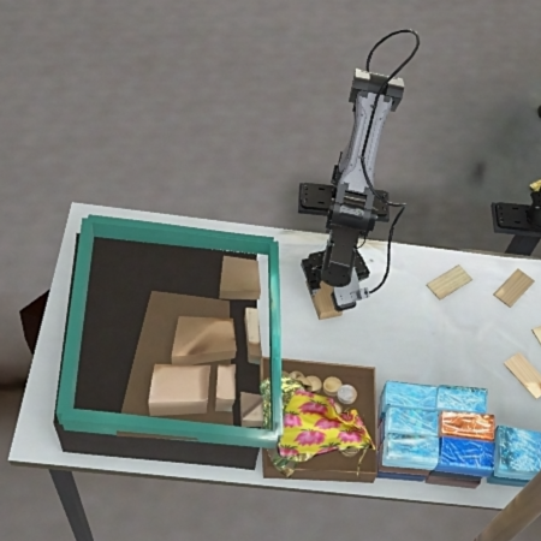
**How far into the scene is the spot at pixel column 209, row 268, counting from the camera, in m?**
1.60 m

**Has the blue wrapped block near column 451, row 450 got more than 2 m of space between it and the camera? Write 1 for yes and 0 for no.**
0

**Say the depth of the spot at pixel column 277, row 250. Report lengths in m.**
1.59 m

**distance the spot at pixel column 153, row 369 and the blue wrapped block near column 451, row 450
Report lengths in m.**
0.55 m

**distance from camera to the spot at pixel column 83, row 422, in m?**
1.36 m

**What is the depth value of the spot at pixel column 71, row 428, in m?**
1.38 m

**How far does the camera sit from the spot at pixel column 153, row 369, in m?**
1.44 m

